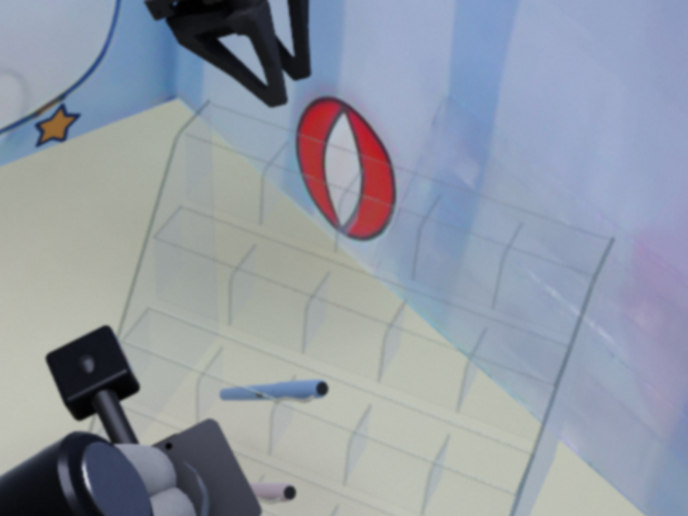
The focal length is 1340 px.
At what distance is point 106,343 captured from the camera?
78.3 centimetres

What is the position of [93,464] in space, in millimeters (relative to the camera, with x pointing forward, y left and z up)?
(596, 110, -91)

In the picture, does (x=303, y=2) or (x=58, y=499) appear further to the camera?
(x=303, y=2)

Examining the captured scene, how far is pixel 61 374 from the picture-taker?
30.52 inches

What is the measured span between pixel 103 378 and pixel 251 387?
0.771 feet

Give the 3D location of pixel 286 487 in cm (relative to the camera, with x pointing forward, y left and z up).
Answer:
(92.9, 4.0, -15.9)

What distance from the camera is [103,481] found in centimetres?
59.5

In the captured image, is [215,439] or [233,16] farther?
[233,16]

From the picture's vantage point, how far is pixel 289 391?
3.086 ft

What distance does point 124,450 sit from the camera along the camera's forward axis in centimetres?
70.1

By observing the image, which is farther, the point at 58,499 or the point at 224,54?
the point at 224,54

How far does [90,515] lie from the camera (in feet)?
1.902

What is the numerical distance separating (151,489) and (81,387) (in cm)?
9.4

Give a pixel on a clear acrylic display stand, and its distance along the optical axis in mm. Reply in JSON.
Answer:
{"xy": [398, 322], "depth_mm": 967}

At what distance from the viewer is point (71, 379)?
771 millimetres

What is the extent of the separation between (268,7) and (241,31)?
0.073 ft

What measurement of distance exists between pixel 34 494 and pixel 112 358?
0.196 metres

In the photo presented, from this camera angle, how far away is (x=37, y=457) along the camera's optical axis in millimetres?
600
